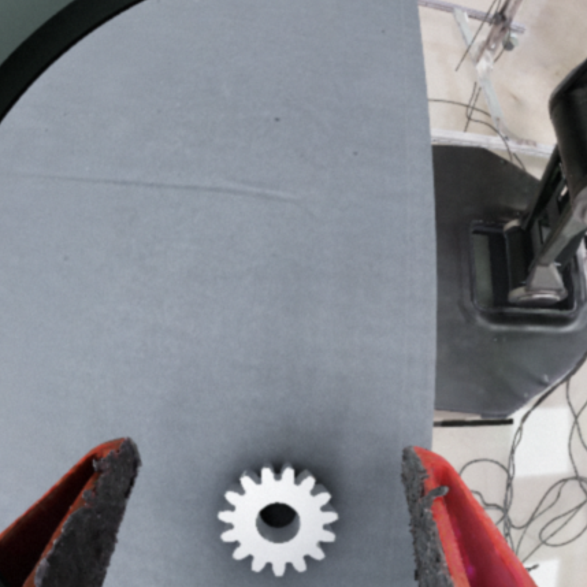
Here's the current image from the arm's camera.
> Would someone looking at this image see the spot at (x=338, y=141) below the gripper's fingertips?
no
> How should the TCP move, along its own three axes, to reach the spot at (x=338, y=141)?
right by 2.3cm; up by 8.4cm; forward by 15.0cm
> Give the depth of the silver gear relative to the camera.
around 13.6cm
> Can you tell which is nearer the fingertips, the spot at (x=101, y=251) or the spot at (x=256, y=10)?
the spot at (x=101, y=251)
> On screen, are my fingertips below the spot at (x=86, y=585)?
no
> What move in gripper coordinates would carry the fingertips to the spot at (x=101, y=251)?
left by 9.1cm; up by 3.4cm; forward by 10.3cm
